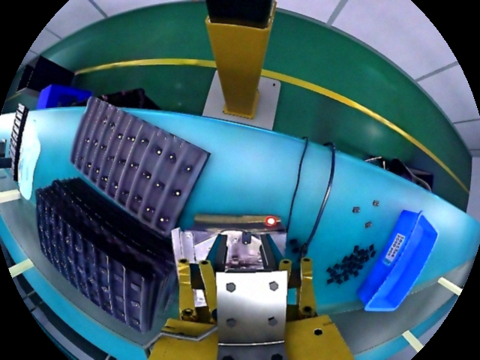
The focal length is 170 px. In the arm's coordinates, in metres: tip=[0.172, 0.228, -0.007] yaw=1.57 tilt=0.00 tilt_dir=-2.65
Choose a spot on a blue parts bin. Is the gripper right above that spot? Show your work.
Blue parts bin: at (405, 240)
Going straight down, the gripper lands at: (243, 233)
Gap right in the picture ~ 0.416 m
Gap up in the picture ~ -0.083 m
Picture right, in the arm's axes = (cos(yaw), sin(yaw)) = (cos(1.57), sin(1.57)) = (0.001, 1.000)
Picture up, in the arm's axes = (-sin(yaw), cos(yaw)) = (-1.000, 0.001)
Move = gap right * picture right + gap up * picture up = 0.416 * (0.001, 1.000) + (-0.083) * (-1.000, 0.001) = (0.083, 0.416) m
New position = tip + move = (0.172, 0.228) + (0.083, 0.416) = (0.255, 0.644) m
Length of the move = sqrt(0.083**2 + 0.416**2) = 0.424 m
Lined up (within 0.02 m)? 0.424 >= 0.02, so no
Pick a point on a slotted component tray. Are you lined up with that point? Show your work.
Slotted component tray: at (166, 205)
Going straight down, the gripper lands at: (243, 233)
Gap right in the picture ~ -0.148 m
Gap up in the picture ~ 0.022 m
Picture right, in the arm's axes = (cos(yaw), sin(yaw)) = (cos(1.57), sin(1.57)) = (0.001, 1.000)
Picture up, in the arm's axes = (-sin(yaw), cos(yaw)) = (-1.000, 0.001)
Move = gap right * picture right + gap up * picture up = -0.148 * (0.001, 1.000) + 0.022 * (-1.000, 0.001) = (-0.022, -0.148) m
New position = tip + move = (0.172, 0.228) + (-0.022, -0.148) = (0.150, 0.080) m
Length of the move = sqrt((-0.022)**2 + (-0.148)**2) = 0.150 m
Lined up (within 0.02 m)? 0.150 >= 0.02, so no
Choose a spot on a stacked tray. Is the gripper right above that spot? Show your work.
Stacked tray: at (104, 208)
Going straight down, the gripper lands at: (243, 233)
Gap right in the picture ~ -0.295 m
Gap up in the picture ~ 0.011 m
Picture right, in the arm's axes = (cos(yaw), sin(yaw)) = (cos(1.57), sin(1.57)) = (0.001, 1.000)
Picture up, in the arm's axes = (-sin(yaw), cos(yaw)) = (-1.000, 0.001)
Move = gap right * picture right + gap up * picture up = -0.295 * (0.001, 1.000) + 0.011 * (-1.000, 0.001) = (-0.011, -0.295) m
New position = tip + move = (0.172, 0.228) + (-0.011, -0.295) = (0.161, -0.067) m
Length of the move = sqrt((-0.011)**2 + (-0.295)**2) = 0.295 m
Lined up (within 0.02 m)? 0.295 >= 0.02, so no
